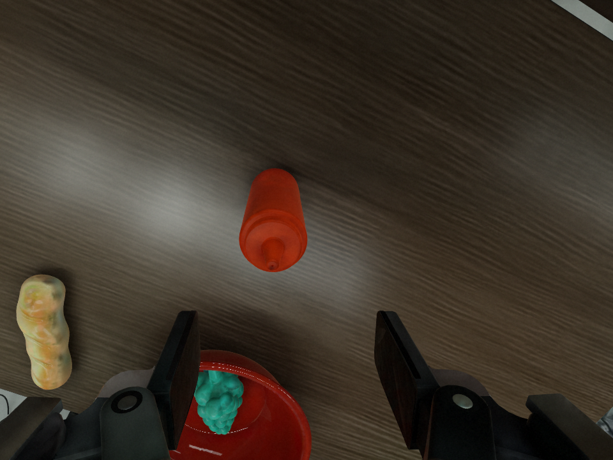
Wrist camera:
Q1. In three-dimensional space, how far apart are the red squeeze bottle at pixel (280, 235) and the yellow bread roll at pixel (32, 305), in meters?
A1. I get 0.207 meters.

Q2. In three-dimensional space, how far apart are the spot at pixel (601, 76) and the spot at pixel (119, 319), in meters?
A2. I get 0.392 meters.

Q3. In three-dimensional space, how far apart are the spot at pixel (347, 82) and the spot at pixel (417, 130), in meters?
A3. I get 0.059 meters.

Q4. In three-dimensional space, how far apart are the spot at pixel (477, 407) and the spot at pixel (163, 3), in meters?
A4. I get 0.252 meters.

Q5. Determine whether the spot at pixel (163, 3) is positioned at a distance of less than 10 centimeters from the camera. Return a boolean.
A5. False

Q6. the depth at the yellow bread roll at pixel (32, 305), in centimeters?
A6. 23.8 centimeters.

